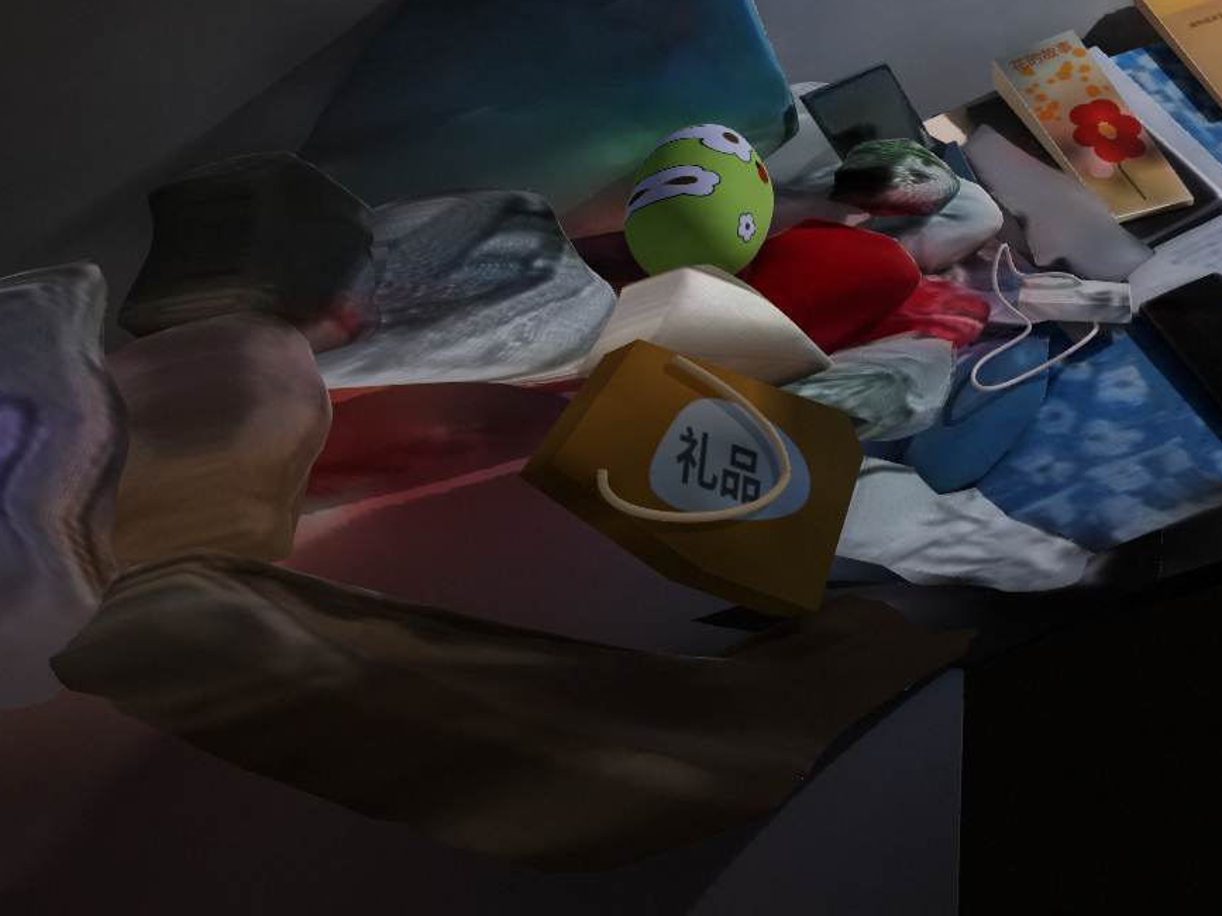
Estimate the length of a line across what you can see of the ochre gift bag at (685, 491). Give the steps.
Physical size ~ 14.3 cm
Edges: (657, 572), (728, 370)
Size in pixels = sqrt((728 - 657)**2 + (572 - 370)**2) = 214 px
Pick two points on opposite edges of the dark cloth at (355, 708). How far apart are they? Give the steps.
Physical size ~ 44.7 cm
Edges: (67, 688), (831, 741)
Size in pixels = sqrt((831 - 67)**2 + (741 - 688)**2) = 766 px
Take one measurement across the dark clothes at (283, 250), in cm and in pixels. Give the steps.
Physical size ~ 16.4 cm
Edges: (152, 239), (373, 258)
Size in pixels = sqrt((373 - 152)**2 + (258 - 239)**2) = 222 px
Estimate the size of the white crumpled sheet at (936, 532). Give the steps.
Physical size ~ 15.9 cm
Edges: (850, 505), (1080, 579)
Size in pixels = sqrt((1080 - 850)**2 + (579 - 505)**2) = 242 px
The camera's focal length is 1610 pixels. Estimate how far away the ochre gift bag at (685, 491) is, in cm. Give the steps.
Depth = focal length * physical size / size in pixels = 1610 * 14.3 / 214 = 107.6 cm
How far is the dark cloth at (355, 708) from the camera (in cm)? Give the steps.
Depth = focal length * physical size / size in pixels = 1610 * 44.7 / 766 = 94.0 cm
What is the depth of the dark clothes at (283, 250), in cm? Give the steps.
Depth = focal length * physical size / size in pixels = 1610 * 16.4 / 222 = 118.9 cm
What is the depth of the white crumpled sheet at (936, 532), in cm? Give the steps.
Depth = focal length * physical size / size in pixels = 1610 * 15.9 / 242 = 105.8 cm
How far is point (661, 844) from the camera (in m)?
0.880
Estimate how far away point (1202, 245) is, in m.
1.241
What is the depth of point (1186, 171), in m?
1.282
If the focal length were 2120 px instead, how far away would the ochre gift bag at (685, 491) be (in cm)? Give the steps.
Depth = focal length * physical size / size in pixels = 2120 * 14.3 / 214 = 141.7 cm
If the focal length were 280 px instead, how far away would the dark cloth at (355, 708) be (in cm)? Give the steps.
Depth = focal length * physical size / size in pixels = 280 * 44.7 / 766 = 16.3 cm
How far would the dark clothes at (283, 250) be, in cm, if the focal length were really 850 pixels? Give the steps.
Depth = focal length * physical size / size in pixels = 850 * 16.4 / 222 = 62.8 cm
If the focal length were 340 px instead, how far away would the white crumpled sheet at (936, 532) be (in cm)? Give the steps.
Depth = focal length * physical size / size in pixels = 340 * 15.9 / 242 = 22.3 cm
